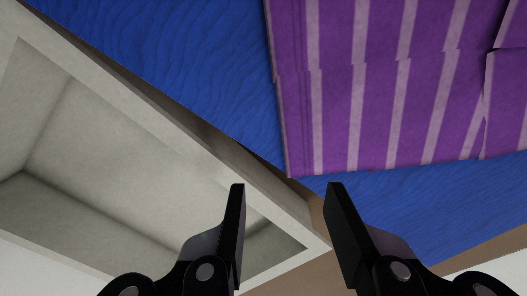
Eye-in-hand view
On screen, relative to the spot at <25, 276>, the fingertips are higher.
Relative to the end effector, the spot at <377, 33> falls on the right.
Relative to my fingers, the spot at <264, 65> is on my left.
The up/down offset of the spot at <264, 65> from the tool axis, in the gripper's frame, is 5.4 cm up.
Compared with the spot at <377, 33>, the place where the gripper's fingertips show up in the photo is lower.
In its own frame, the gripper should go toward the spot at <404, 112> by 8.4 cm to the right and 2.5 cm up.
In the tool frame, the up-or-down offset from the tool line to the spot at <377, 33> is 7.2 cm up.
